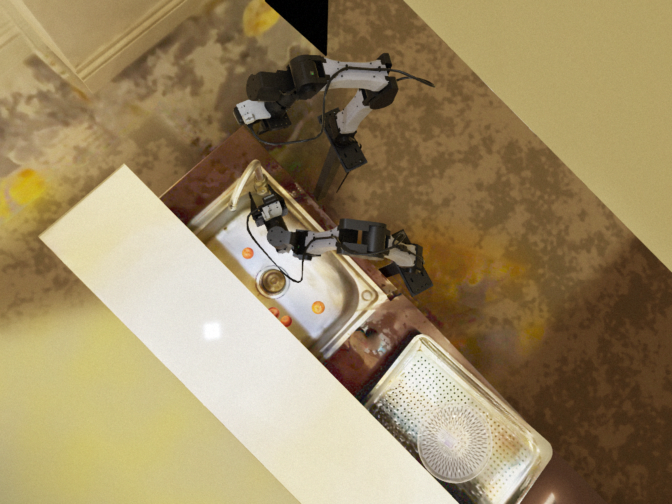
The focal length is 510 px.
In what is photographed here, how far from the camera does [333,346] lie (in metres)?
1.605

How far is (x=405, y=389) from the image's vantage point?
5.296ft

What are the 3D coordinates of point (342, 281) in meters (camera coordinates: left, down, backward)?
(-0.021, 0.102, -1.748)

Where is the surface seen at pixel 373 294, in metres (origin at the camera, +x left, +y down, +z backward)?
(-0.121, 0.136, -1.646)

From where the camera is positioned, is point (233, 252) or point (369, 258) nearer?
point (369, 258)

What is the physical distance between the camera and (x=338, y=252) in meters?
1.292

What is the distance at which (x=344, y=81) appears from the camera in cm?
118.9

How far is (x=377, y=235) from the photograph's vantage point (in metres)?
1.303

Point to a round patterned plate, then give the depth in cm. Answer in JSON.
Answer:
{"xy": [447, 455], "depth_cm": 159.9}

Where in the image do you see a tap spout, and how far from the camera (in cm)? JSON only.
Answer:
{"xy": [261, 176], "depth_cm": 152.8}

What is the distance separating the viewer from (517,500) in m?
1.573

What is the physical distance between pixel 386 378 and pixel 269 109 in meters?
0.860

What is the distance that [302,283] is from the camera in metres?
1.796

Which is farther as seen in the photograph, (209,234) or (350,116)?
(209,234)

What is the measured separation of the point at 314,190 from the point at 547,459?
144.3 centimetres

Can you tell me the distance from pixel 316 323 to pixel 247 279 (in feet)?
0.937

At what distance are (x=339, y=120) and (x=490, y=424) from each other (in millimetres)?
1063

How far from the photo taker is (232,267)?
177.2 centimetres

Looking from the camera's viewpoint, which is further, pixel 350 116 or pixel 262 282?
pixel 262 282
